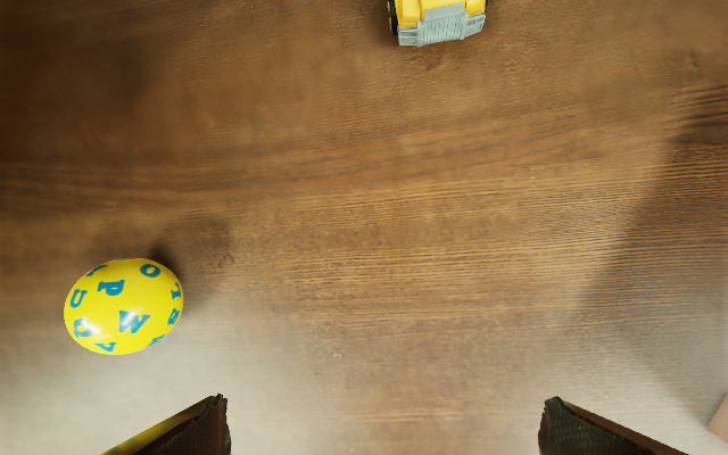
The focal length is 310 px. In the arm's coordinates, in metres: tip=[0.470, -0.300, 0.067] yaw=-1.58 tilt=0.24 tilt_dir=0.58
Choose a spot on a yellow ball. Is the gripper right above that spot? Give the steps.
Yellow ball: at (137, 309)
Going straight down, the gripper lands at: (399, 298)
Gap right in the image ≈ -0.160 m
Gap up in the image ≈ -0.001 m
Image right, in the arm's axes = (cos(yaw), sin(yaw)) = (cos(-1.58), sin(-1.58)) = (-0.009, -1.000)
Image up, in the arm's axes = (-sin(yaw), cos(yaw)) = (1.000, -0.009)
Move = gap right · image right + gap up · image up = -0.160 · (-0.009, -1.000) + (-0.001) · (1.000, -0.009) = (0.000, 0.160) m
Target = tip + move = (0.470, -0.300) + (0.000, 0.160) = (0.470, -0.140) m
Length of the move = √(0.000² + 0.160²) = 0.160 m
Lined up (within 0.02 m)? 0.160 ≥ 0.02, so no
